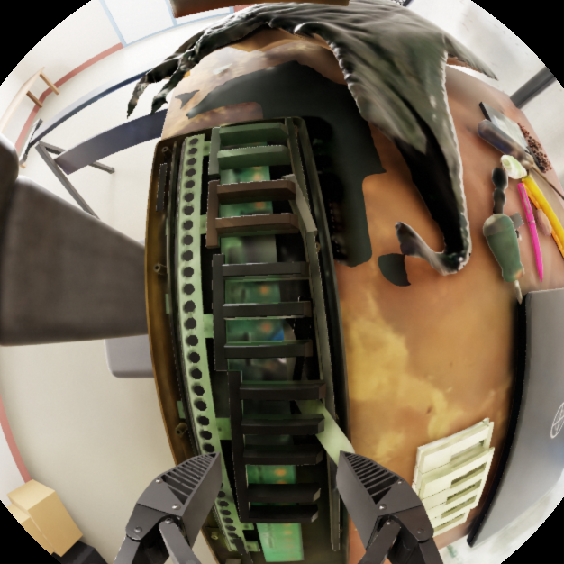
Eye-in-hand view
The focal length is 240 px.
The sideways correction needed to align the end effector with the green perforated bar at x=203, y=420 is 2.1 inches to the left.
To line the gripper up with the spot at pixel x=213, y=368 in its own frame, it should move 1.8 inches to the left and 2.4 inches up.
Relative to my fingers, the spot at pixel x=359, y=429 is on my right.
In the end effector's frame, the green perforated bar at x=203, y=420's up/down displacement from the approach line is 1.0 inches up.
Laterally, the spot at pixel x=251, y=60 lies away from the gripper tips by 1.4 inches to the left.
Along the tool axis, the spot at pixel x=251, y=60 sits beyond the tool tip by 0.8 inches.
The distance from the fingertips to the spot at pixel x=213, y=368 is 3.1 inches.
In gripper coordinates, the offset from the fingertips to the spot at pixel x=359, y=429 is 2.3 inches to the right, 0.4 inches up and 0.8 inches forward.
